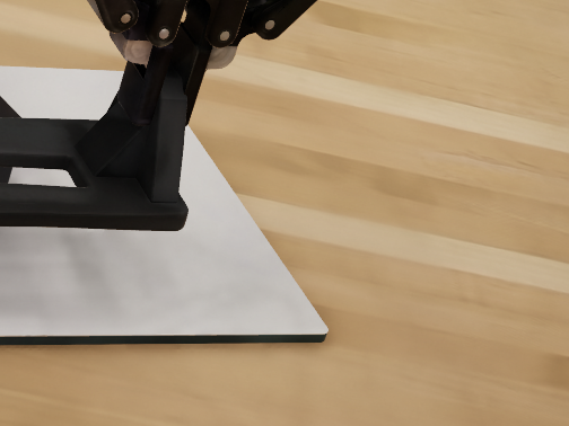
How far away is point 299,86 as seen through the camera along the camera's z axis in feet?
4.419

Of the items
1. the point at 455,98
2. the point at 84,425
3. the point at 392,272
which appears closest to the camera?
the point at 84,425

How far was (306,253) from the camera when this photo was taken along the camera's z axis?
1.216 meters

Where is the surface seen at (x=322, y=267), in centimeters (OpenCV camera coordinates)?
(1.6, 2.3, 121.0)

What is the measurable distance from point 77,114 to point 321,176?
0.377 ft

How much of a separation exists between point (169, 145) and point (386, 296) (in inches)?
6.08

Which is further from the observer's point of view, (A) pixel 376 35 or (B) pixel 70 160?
(A) pixel 376 35

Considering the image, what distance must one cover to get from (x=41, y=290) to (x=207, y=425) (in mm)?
91

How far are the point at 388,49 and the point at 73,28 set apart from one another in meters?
0.171

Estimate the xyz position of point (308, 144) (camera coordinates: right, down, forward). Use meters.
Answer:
(0.011, -0.031, 1.300)

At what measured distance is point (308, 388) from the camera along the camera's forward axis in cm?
112.7

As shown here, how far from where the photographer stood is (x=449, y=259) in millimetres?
1248

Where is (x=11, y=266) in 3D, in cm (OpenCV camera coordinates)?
(-10.9, 2.1, 112.9)

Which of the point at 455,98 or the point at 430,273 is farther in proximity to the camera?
the point at 455,98

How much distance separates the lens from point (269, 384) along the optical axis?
112.1 centimetres

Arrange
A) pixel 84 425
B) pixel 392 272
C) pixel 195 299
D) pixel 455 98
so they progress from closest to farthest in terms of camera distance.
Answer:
1. pixel 84 425
2. pixel 195 299
3. pixel 392 272
4. pixel 455 98

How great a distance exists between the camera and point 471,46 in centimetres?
143.9

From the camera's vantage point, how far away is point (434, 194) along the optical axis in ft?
4.247

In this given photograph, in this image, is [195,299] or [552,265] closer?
[195,299]

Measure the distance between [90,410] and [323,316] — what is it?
0.469 feet

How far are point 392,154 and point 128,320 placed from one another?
23.5 cm

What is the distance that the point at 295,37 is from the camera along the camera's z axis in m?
1.389

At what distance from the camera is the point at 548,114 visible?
1.399 meters
